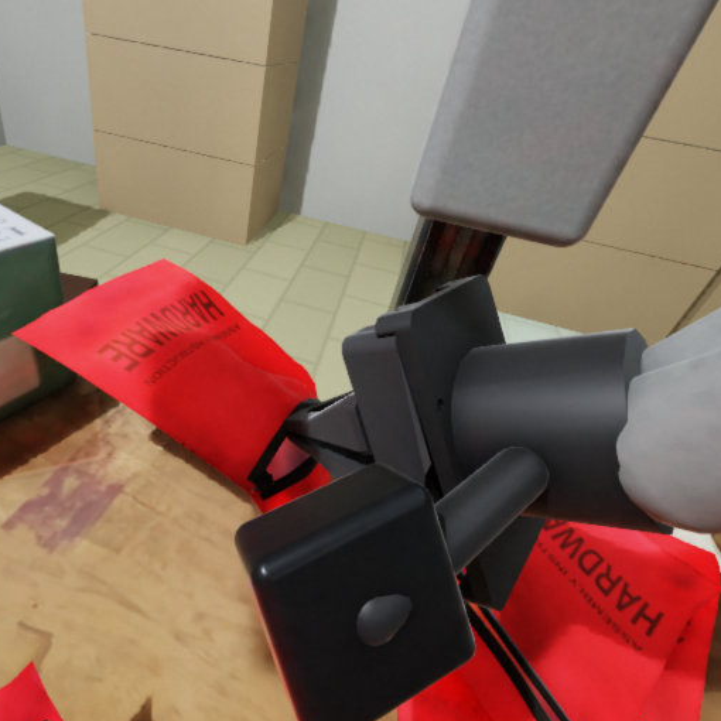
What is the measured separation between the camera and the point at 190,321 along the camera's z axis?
0.269 metres

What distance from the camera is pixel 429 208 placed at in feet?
1.483

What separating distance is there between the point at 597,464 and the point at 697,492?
0.019 metres

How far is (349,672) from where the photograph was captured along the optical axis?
0.095 meters

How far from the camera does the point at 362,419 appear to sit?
0.161 metres

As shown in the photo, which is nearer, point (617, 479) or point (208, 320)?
point (617, 479)

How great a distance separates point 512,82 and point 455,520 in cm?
39.5

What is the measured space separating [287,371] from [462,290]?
0.493ft

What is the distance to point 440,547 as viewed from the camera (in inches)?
4.08

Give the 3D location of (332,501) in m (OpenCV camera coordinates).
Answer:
(-0.010, 0.030, 0.103)

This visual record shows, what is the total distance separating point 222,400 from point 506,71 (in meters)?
0.356

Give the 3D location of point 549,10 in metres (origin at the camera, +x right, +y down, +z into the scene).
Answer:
(0.131, -0.272, 0.358)

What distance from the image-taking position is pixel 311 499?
106 millimetres

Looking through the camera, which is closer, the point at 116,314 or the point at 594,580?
the point at 116,314

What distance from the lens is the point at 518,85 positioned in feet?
1.273

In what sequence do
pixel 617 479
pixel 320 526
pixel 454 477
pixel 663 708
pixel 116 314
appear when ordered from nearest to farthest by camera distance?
pixel 320 526
pixel 617 479
pixel 454 477
pixel 116 314
pixel 663 708

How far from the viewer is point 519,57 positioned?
37.6 cm
